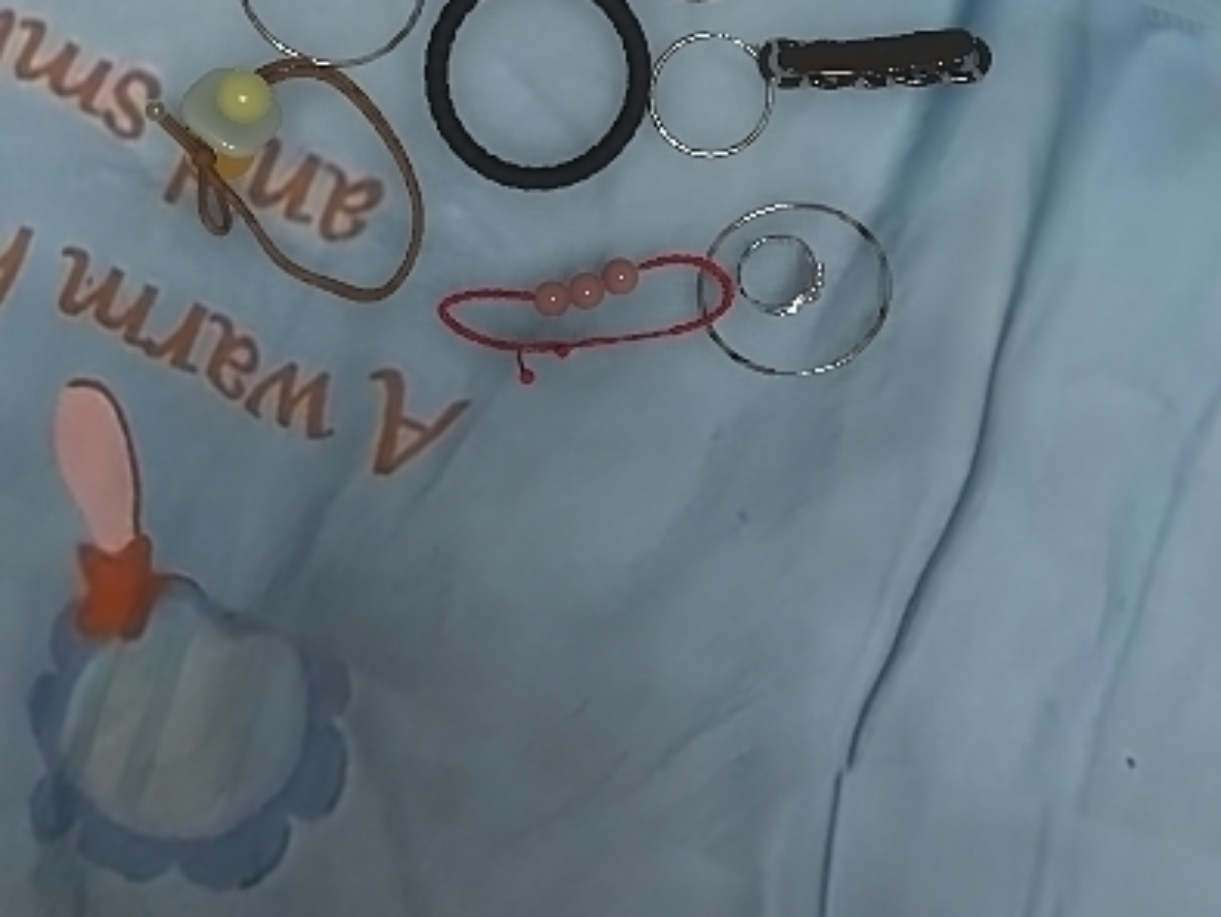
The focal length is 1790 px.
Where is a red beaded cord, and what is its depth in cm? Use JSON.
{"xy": [559, 292], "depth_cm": 42.0}
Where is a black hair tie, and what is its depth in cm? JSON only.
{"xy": [506, 178], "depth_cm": 42.5}
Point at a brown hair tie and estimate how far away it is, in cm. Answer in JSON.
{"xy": [230, 125], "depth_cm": 39.7}
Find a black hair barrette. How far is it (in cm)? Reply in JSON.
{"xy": [825, 57], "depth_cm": 42.8}
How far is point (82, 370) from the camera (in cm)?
39.4
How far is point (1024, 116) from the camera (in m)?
0.427
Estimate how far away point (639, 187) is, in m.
0.438
